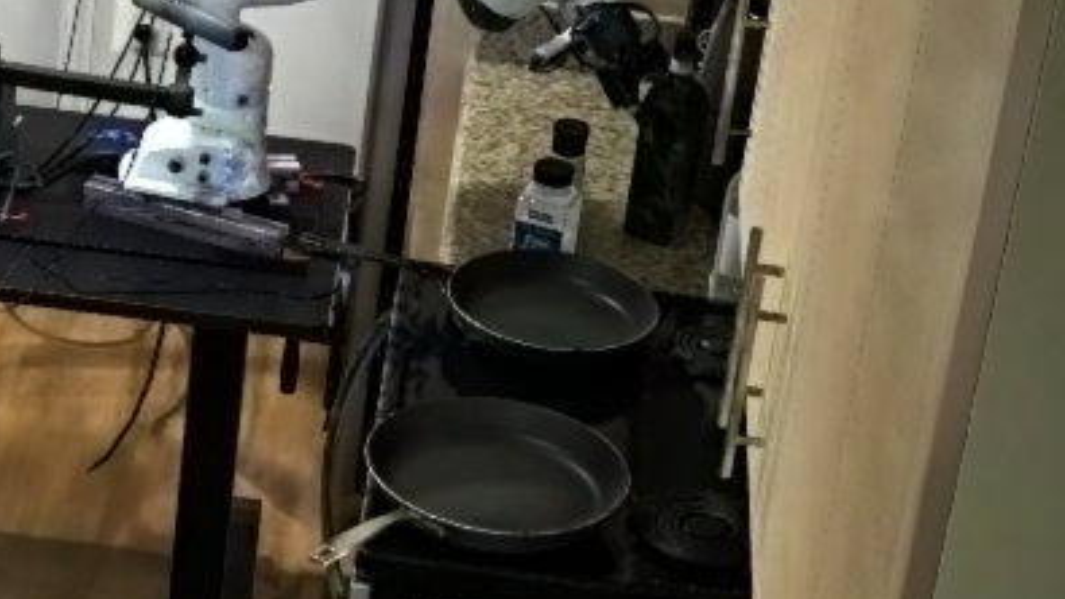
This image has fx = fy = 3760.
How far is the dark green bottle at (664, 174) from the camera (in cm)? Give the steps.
Physical size ~ 27.0 cm
Edge pixels: (653, 245), (682, 62)
Size in pixels = sqrt((682 - 653)**2 + (245 - 62)**2) = 185 px
Depth = focal length * physical size / size in pixels = 3760 * 27.0 / 185 = 548.8 cm
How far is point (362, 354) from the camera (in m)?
4.959
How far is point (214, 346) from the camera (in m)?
5.557
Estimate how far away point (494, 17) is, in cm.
516.8
